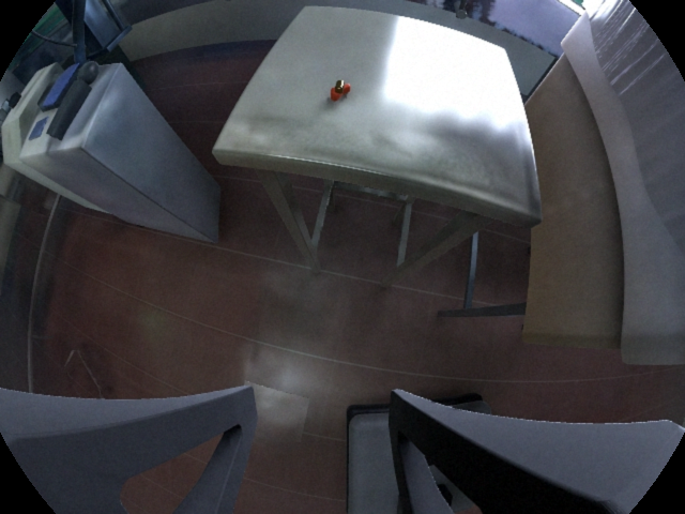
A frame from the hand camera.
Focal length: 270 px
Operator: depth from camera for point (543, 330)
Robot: That's 27.3 cm.
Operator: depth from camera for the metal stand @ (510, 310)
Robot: That's 47.5 cm.
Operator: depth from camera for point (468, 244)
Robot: That's 97.3 cm.
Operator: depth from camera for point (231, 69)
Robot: That's 119.1 cm.
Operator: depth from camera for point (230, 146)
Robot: That's 20.5 cm.
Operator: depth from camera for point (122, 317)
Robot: That's 88.1 cm.
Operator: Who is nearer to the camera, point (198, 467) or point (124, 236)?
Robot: Point (198, 467), I think.
